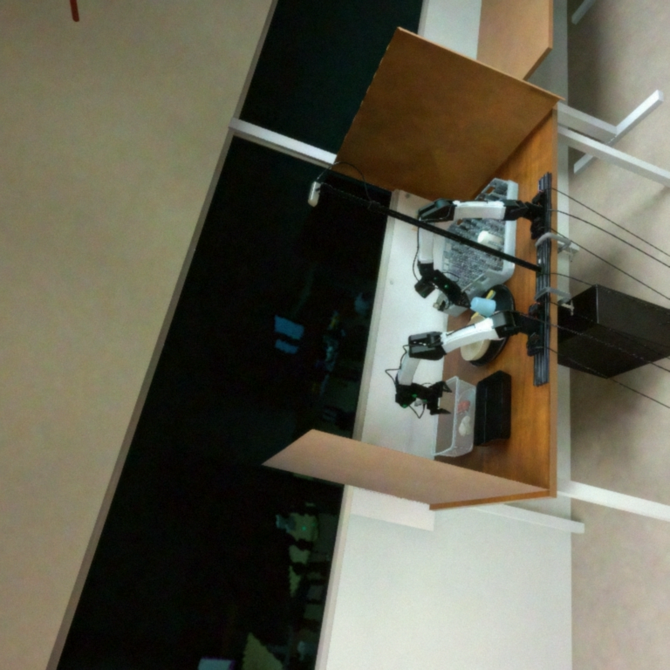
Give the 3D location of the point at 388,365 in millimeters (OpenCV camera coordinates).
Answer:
(255, 143, 2531)

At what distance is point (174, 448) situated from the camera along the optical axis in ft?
7.092

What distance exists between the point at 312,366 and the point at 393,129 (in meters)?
1.191

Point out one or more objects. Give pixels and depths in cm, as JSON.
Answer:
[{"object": "black rectangular tray", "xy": [488, 404], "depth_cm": 210.5}]

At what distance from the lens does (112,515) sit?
2014mm

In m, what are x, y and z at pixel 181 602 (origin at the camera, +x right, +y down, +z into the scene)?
(-0.570, 0.995, 1.984)

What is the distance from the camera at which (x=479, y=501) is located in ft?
6.517

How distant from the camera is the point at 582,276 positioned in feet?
9.753

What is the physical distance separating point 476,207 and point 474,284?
40.6 cm

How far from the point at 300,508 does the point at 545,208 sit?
156.2cm

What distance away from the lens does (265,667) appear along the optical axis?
6.538ft

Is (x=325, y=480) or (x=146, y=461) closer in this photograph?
(x=146, y=461)

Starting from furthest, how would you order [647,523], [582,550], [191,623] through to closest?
1. [582,550]
2. [647,523]
3. [191,623]

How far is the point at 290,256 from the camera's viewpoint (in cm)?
263.4

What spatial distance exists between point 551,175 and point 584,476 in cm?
140.7

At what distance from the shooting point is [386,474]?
187.2 centimetres

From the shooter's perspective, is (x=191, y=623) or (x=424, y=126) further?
(x=424, y=126)

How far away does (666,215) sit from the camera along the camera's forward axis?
8.206 feet
